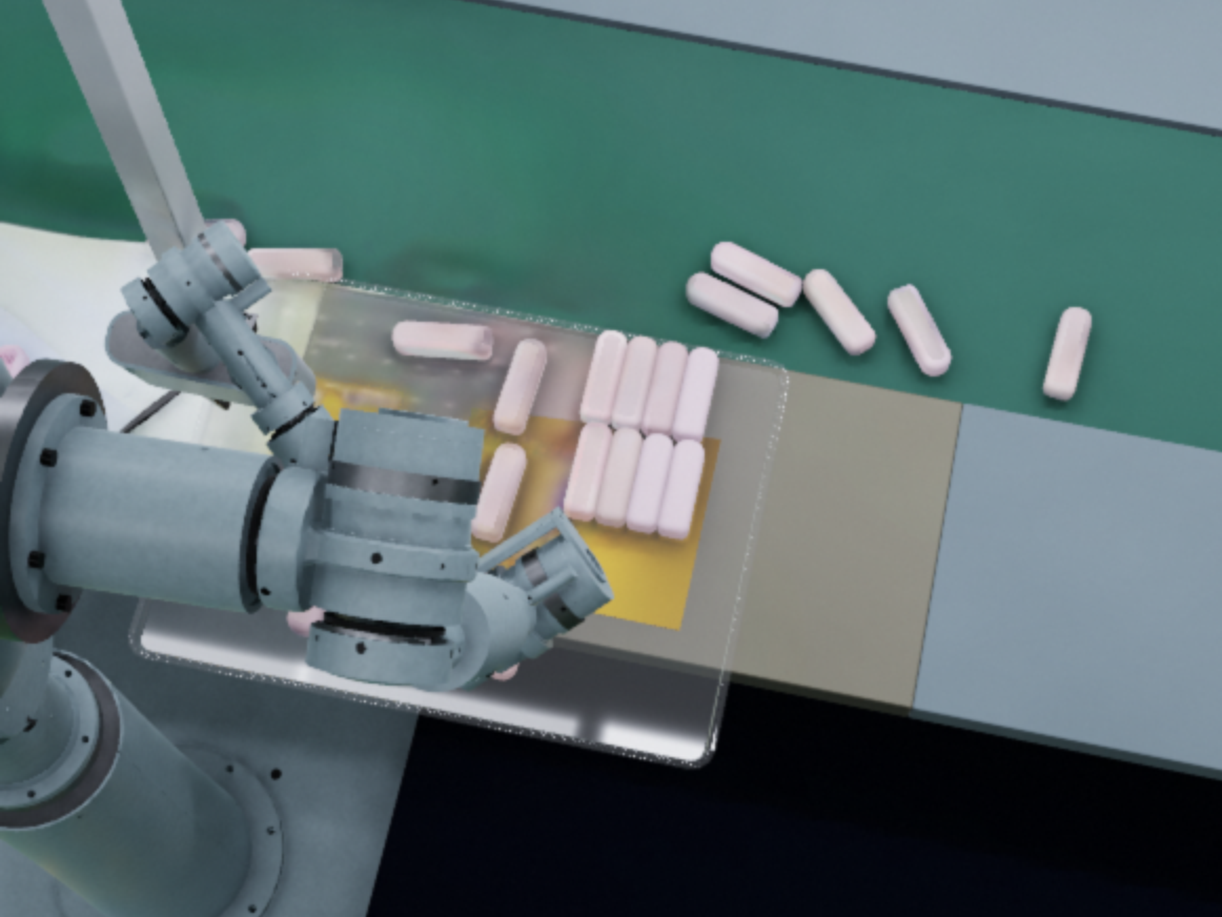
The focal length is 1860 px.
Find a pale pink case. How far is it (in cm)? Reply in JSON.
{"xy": [714, 295], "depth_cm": 184.4}
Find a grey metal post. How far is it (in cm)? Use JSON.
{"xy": [137, 125], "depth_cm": 158.5}
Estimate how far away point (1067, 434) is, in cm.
181.1
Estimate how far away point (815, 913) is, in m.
1.95
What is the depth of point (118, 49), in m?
1.51
